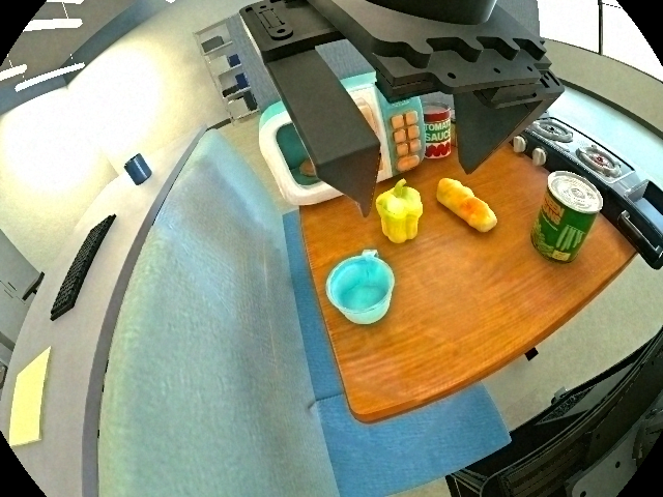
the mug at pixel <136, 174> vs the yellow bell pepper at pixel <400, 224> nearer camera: The yellow bell pepper
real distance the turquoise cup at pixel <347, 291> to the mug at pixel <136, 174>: 88.2cm
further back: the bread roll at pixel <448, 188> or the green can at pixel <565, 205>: The bread roll
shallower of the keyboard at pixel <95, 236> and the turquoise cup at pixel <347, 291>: The turquoise cup
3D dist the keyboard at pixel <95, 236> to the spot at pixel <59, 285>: 21.5cm
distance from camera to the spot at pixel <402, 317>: 23.6cm
